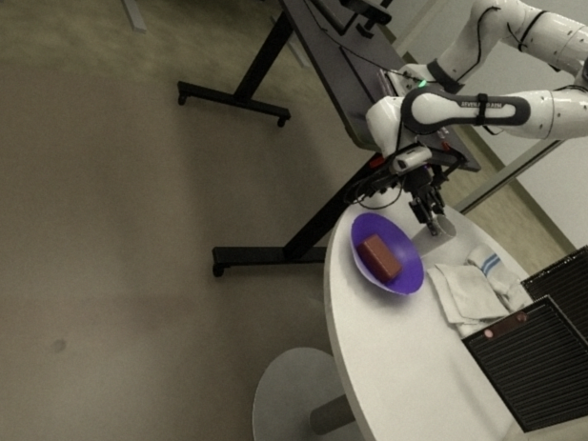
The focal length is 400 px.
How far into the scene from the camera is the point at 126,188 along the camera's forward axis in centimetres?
156.8

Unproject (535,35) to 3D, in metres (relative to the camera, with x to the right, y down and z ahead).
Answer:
(0.605, -0.465, 0.925)

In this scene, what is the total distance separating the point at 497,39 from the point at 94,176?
4.715ft

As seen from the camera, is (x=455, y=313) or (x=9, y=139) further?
(x=9, y=139)

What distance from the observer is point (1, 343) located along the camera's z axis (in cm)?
111.8

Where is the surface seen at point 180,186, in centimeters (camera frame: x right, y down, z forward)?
(-48.4, -15.8, 171.5)

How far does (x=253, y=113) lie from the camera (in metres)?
2.29

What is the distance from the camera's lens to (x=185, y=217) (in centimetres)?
164.0

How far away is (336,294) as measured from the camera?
799 millimetres

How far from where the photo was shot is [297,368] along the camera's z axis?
5.027 ft

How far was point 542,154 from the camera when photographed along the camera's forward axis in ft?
7.13

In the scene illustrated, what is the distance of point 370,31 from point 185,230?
1105mm

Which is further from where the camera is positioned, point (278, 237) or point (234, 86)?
point (234, 86)

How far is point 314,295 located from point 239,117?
1078 millimetres

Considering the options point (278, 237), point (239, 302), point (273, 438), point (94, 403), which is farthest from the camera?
point (278, 237)

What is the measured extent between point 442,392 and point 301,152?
67.47 inches

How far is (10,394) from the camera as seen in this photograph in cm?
107.6
